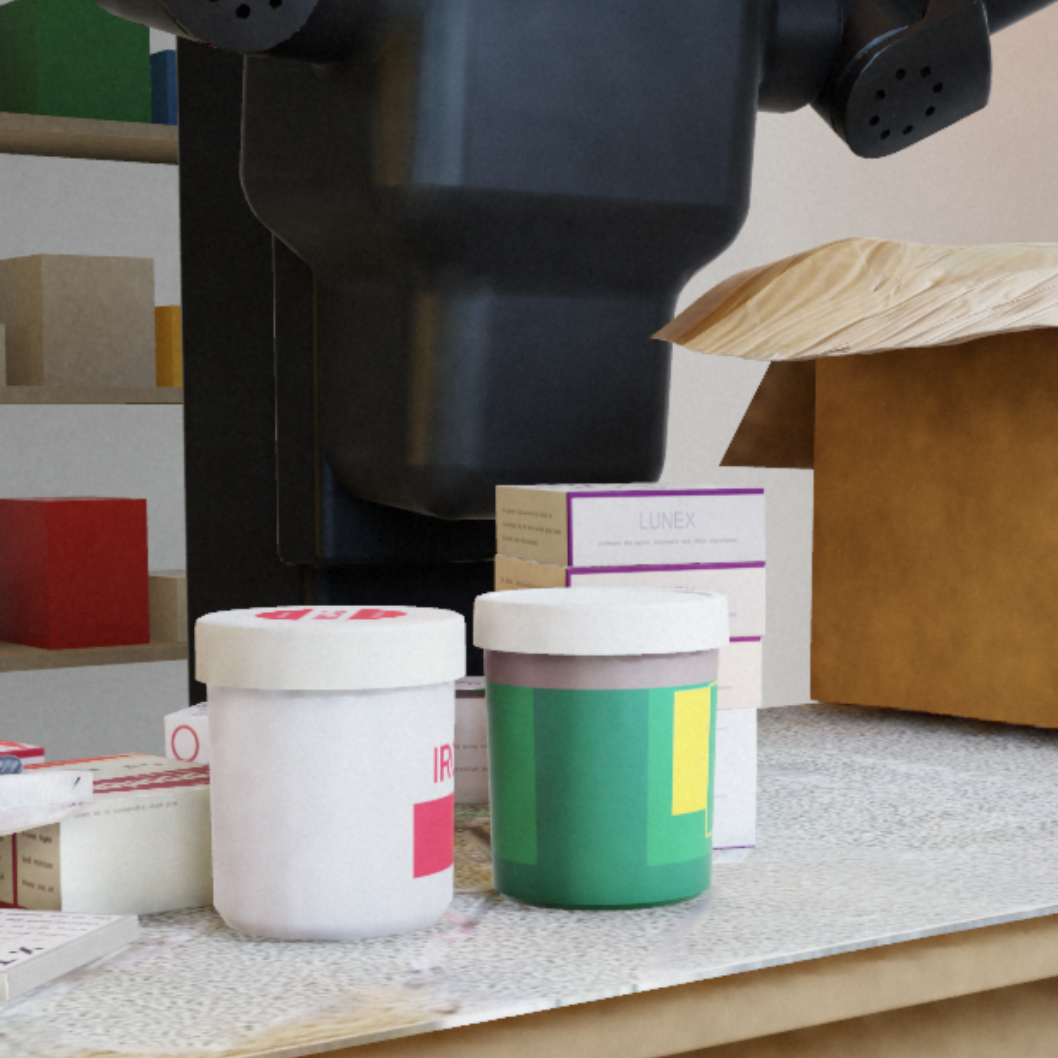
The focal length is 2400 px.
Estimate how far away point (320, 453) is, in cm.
142.5
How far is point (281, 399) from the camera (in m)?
1.453
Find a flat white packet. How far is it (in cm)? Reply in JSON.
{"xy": [19, 964], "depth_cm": 64.8}
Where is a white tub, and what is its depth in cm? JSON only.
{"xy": [295, 778], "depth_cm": 70.2}
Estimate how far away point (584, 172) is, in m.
1.335
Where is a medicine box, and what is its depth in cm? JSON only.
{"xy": [525, 523], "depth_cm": 88.6}
